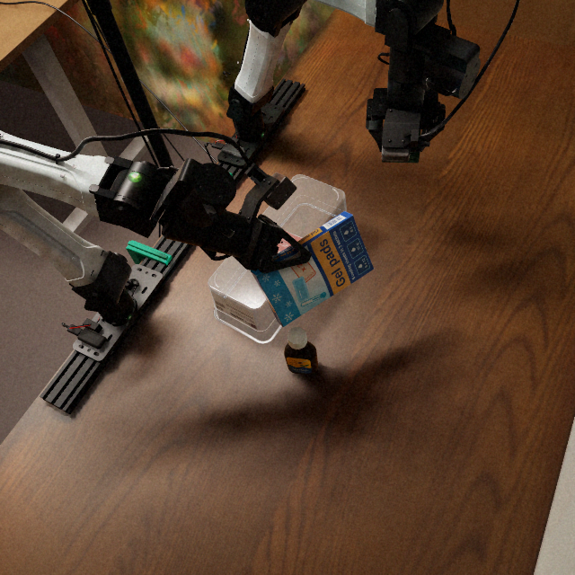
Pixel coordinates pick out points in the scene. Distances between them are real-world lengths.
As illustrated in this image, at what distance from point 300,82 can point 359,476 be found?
3.106 feet

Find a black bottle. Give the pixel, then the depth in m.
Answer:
[308, 357], 0.874 m

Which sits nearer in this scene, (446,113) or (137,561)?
(137,561)

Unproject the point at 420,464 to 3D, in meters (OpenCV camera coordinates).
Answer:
(0.202, 0.267, 0.831)

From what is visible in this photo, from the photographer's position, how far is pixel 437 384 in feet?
2.933

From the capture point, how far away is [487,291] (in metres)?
0.976

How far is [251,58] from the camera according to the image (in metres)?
0.999

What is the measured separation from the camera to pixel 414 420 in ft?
2.846

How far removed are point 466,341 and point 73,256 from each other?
2.142 ft

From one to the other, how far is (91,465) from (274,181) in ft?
1.796

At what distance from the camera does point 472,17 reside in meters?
1.365

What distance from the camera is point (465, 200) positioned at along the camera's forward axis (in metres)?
1.092

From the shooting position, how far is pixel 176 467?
34.22 inches

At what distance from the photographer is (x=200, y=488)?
0.848 meters

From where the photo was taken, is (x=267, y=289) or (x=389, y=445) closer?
(x=267, y=289)

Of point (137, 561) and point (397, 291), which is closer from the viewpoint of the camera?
point (137, 561)

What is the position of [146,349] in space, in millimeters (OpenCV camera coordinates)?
(-254, 113, 990)

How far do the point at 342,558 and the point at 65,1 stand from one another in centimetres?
175.8
